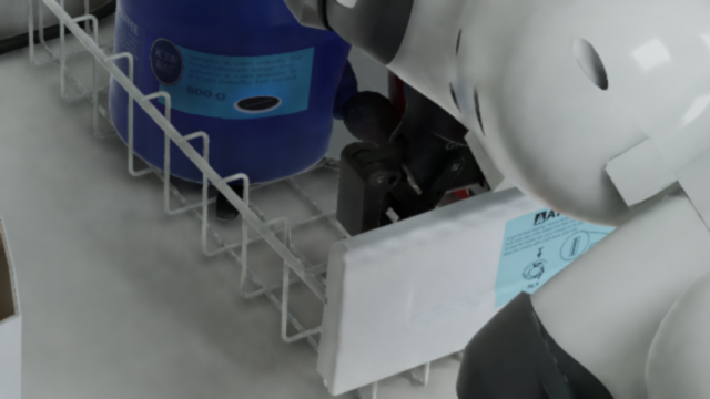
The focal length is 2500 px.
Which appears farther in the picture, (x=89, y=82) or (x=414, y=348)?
(x=89, y=82)

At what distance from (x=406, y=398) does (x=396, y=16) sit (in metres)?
0.465

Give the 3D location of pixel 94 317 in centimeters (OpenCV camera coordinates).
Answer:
(-15.2, 6.9, 145.9)

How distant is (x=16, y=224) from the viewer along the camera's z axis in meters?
1.523

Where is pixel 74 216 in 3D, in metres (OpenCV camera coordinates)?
(-0.172, 0.011, 1.533)

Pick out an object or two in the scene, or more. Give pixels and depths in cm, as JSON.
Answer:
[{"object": "white dish rack", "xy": [411, 311], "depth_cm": 136.4}]

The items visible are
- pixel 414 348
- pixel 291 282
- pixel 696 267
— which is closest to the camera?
pixel 696 267

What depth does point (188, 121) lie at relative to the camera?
153.0 cm

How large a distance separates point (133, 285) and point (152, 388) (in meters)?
0.092

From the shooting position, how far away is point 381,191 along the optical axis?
1.354 m

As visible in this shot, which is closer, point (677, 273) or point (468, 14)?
point (677, 273)

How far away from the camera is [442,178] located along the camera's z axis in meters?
1.370

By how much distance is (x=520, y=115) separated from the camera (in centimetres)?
85.7

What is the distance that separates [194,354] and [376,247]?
0.171 meters

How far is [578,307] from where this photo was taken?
32.24 inches

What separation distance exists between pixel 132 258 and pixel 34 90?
0.610 ft

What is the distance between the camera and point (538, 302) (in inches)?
33.01

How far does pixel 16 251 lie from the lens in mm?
1502
